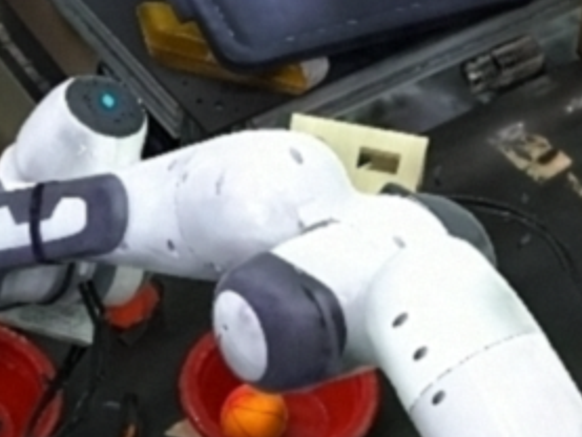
[request] I'd like the distance from the camera to the spot at pixel (47, 118).
[reply] about 3.1 meters
[request] Which of these is closer to the viewer: the spot at pixel (431, 164) or the spot at pixel (322, 343)?
[reply] the spot at pixel (322, 343)
[request] Estimate how far from the lens the spot at pixel (232, 95) is.
[reply] about 3.6 meters
[request] How far away does the spot at pixel (93, 335) sit from the point where this was shot?
[reply] about 3.1 meters
[request] Work out how far the spot at pixel (545, 110) is from the camera's viewpoint.
[reply] about 3.7 meters
[request] From the camera, how far is the spot at pixel (574, 362)?
[reply] about 3.5 meters
